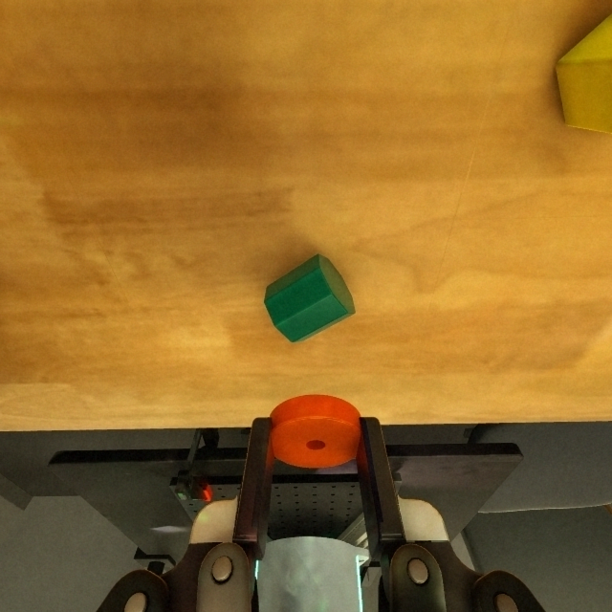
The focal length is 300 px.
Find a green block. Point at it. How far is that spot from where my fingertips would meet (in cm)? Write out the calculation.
Where the fingertips would meet: at (315, 428), depth ~ 11.7 cm
Green block: at (328, 296), depth ~ 15.2 cm
Ahead = object depth - fingertip depth = 15.2 - 11.7 = 3.5 cm
Right of the fingertips ~ 0.8 cm
Down from the fingertips ~ -5.2 cm
Distance = sqrt(ahead**2 + right**2 + down**2) = sqrt(3.5**2 + 0.8**2 + (-5.2)**2) = 6.3 cm
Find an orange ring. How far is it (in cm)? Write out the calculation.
Pixel: (299, 421)
Edges: (271, 430), (360, 430)
Apparent size = 360 - 271 = 89 px
Real size ~ 3.1 cm
Distance from the camera = focal length * real size / apparent size = 300 * 3.1 / 89 = 10.4 cm
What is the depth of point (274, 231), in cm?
17.1
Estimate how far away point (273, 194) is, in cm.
15.8
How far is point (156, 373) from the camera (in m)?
0.244
